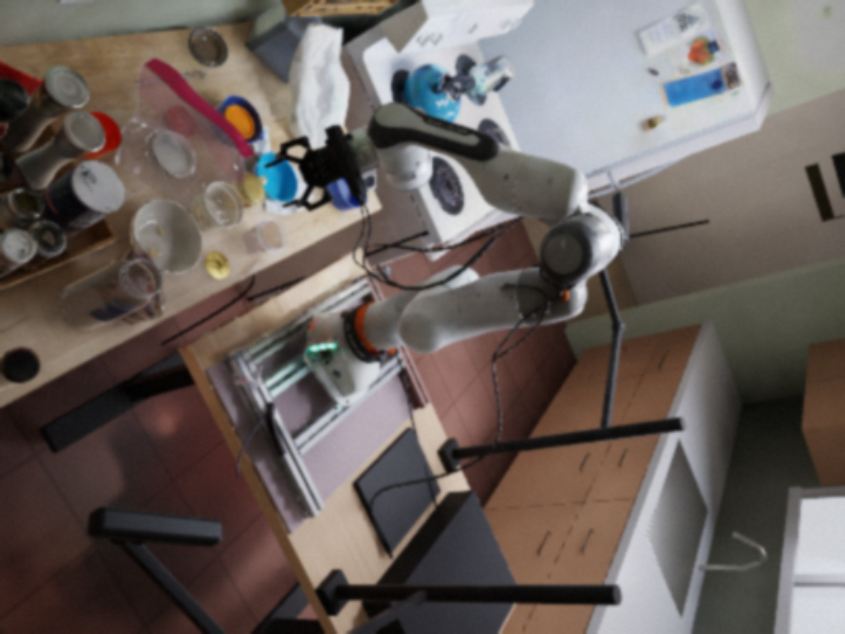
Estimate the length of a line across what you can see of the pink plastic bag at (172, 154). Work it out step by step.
True span ≈ 19.8 cm
Opposite edges: (151, 188), (207, 102)
Span in the image = √((207 - 151)² + (188 - 102)²) = 103 px
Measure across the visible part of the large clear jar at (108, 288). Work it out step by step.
True span ≈ 8.0 cm
Opposite edges: (99, 271), (122, 316)
Span in the image = √((122 - 99)² + (316 - 271)²) = 51 px
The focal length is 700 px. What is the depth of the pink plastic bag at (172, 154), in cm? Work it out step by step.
Distance from the camera = focal length × true span / span in the image = 700 × 19.8 / 103 = 134.6 cm
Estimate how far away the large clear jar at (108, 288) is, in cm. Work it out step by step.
Distance from the camera = focal length × true span / span in the image = 700 × 8.0 / 51 = 109.8 cm
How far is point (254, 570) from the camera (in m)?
2.407
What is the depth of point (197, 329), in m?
2.442
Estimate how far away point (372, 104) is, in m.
2.049
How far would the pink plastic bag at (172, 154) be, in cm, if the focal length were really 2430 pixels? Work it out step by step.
Distance from the camera = focal length × true span / span in the image = 2430 × 19.8 / 103 = 467.1 cm
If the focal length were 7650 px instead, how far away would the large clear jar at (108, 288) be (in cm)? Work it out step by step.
Distance from the camera = focal length × true span / span in the image = 7650 × 8.0 / 51 = 1200.0 cm
